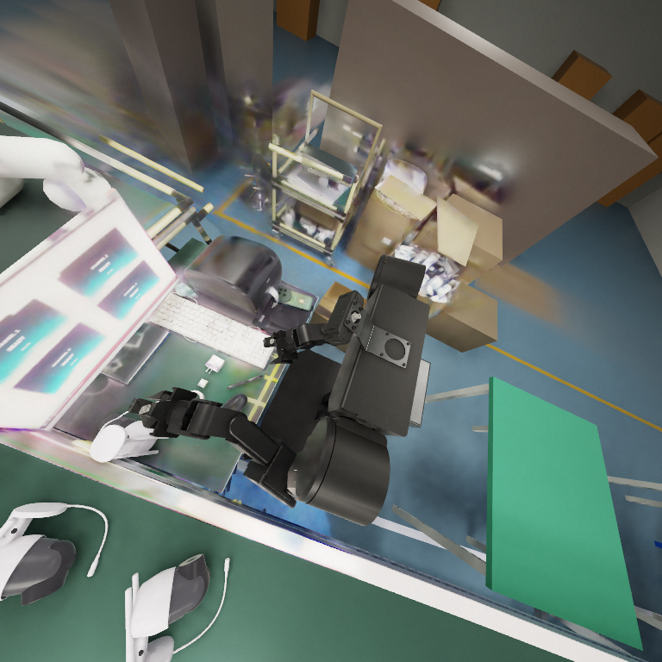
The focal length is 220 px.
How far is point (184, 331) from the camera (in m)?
0.80
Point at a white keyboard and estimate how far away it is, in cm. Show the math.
Location: (243, 349)
Opposite edges: (160, 305), (270, 355)
Span in pixels = √((270 − 160)² + (355 − 305)²) = 121 px
Real span ≈ 44.3 cm
Depth = focal length × real span ÷ span in pixels = 220 × 44.3 ÷ 121 = 80.5 cm
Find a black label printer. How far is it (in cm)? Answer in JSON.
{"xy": [221, 266], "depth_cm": 72.6}
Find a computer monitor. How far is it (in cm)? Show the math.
Location: (89, 290)
Opposite edges: (9, 266), (113, 356)
Span in pixels = √((113 − 9)² + (356 − 266)²) = 138 px
Real span ≈ 31.9 cm
Depth = focal length × real span ÷ span in pixels = 220 × 31.9 ÷ 138 = 50.9 cm
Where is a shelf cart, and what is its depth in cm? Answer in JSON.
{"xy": [319, 222], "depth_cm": 187.5}
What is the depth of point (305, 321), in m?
0.94
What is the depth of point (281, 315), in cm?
92.5
